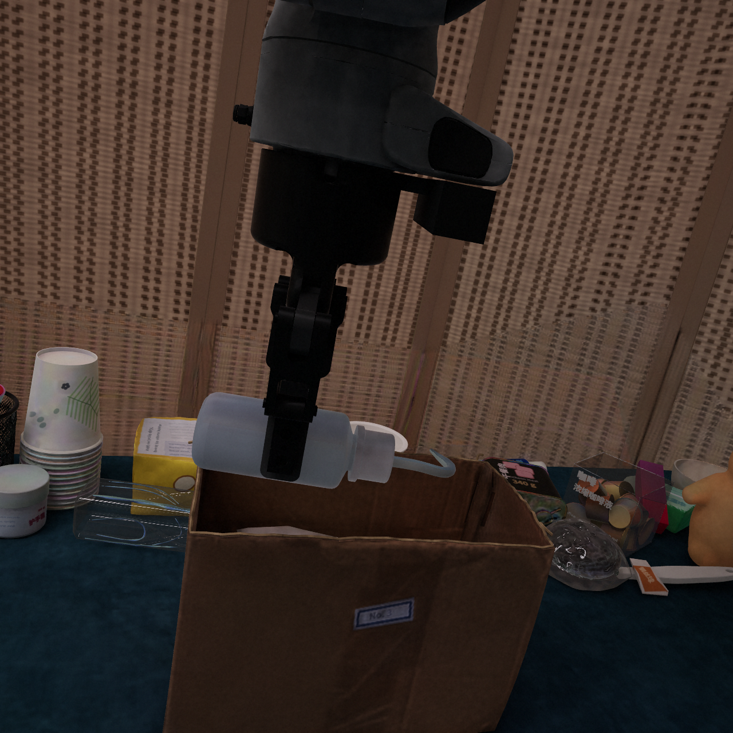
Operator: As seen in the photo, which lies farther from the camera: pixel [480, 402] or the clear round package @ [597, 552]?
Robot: It's pixel [480, 402].
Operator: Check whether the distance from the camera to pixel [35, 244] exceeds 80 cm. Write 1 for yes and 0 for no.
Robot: 1
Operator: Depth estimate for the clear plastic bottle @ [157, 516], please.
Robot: Close to 56.2 cm.
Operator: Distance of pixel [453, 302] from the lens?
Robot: Its depth is about 140.5 cm.
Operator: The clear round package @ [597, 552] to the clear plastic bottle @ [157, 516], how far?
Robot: Around 43.2 cm, point to point.
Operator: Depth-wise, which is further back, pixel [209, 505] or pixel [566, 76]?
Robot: Pixel [566, 76], I'd say.
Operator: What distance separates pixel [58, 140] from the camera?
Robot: That's 114.5 cm.
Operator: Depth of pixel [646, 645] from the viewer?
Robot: 58.5 cm, roughly.
